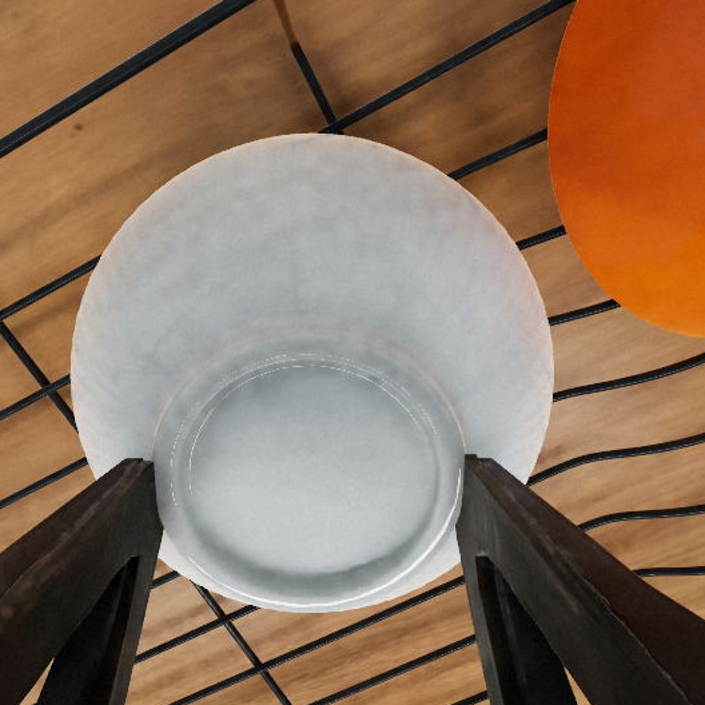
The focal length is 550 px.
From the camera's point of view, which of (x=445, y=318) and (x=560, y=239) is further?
(x=560, y=239)

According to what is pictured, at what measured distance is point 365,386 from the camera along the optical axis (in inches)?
3.52

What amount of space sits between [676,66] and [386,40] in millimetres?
89

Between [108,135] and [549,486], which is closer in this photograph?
[108,135]

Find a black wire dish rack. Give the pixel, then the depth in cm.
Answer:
(82,98), 10.9 cm

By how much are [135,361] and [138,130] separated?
0.107m

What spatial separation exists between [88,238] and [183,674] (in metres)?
0.193

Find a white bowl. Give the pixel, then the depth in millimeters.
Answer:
(226, 311), 89 millimeters

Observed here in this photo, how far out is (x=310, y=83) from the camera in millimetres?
142

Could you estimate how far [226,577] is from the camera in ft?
0.314

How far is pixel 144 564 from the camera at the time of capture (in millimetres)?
86

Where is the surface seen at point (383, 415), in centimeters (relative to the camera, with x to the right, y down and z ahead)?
(0.5, 1.0, 9.1)

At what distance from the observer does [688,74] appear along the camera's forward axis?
103 mm

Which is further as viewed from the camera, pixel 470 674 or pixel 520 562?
pixel 470 674

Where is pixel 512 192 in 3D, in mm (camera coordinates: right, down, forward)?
(53, -53, 182)

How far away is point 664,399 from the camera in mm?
211

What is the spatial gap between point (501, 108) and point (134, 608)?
167mm

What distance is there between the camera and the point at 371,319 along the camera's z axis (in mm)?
89

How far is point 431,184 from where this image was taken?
0.355 feet
